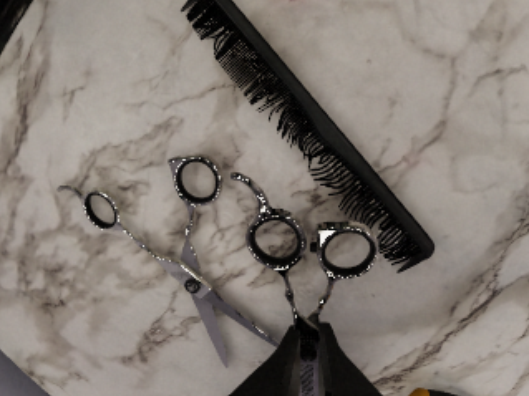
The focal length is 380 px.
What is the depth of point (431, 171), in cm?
17.9
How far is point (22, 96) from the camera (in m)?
0.173
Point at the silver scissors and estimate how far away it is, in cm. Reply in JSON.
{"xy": [309, 348], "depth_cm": 17.7}
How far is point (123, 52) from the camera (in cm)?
16.3
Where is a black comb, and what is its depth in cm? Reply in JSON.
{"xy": [378, 191], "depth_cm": 17.9}
